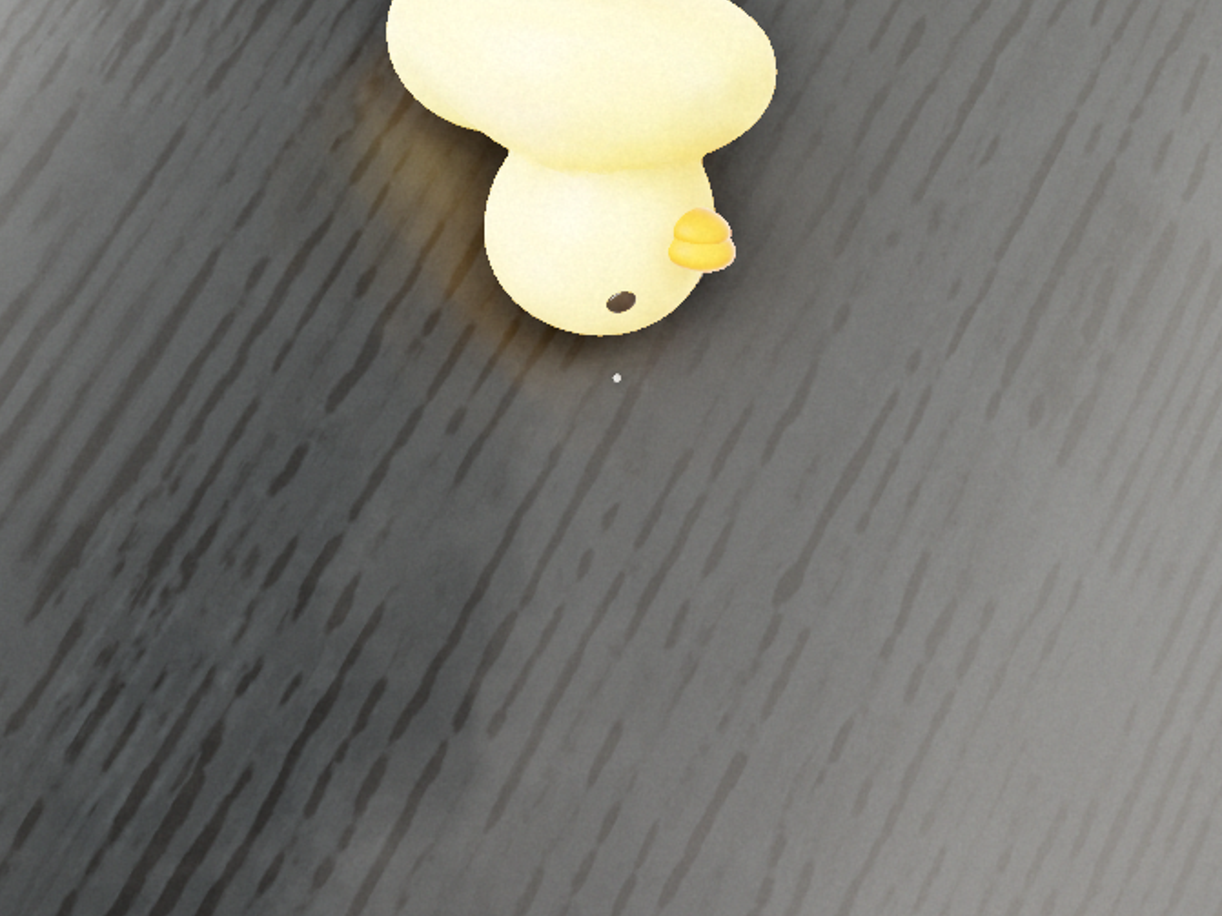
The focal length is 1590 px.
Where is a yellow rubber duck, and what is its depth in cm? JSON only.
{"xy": [641, 66], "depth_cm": 17.4}
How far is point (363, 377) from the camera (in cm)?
20.5
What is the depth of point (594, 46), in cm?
17.3
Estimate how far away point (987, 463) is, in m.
0.22
